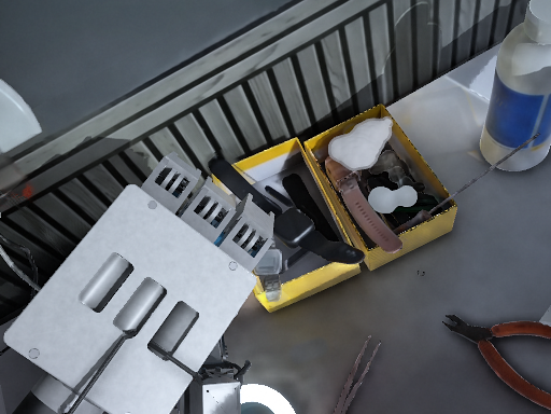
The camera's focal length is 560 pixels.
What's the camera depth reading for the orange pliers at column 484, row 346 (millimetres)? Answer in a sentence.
The orange pliers at column 484, row 346 are at a depth of 488 mm.
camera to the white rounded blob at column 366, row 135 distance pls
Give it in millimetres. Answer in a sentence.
The white rounded blob at column 366, row 135 appears at a camera distance of 569 mm.
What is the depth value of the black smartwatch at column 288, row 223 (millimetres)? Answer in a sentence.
Along the camera's viewing axis, the black smartwatch at column 288, row 223 is 570 mm out.
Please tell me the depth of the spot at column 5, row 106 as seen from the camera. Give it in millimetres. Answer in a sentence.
The camera is separated from the spot at column 5, row 106 by 415 mm.
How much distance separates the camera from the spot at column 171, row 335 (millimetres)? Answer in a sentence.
The distance from the camera to the spot at column 171, row 335 comes out to 334 mm.
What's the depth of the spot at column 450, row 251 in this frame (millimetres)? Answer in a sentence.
The spot at column 450, row 251 is at a depth of 547 mm.
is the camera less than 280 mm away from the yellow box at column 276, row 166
no
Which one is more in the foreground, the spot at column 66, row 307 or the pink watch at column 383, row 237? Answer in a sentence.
The nearer to the camera, of the spot at column 66, row 307 and the pink watch at column 383, row 237, is the spot at column 66, row 307.
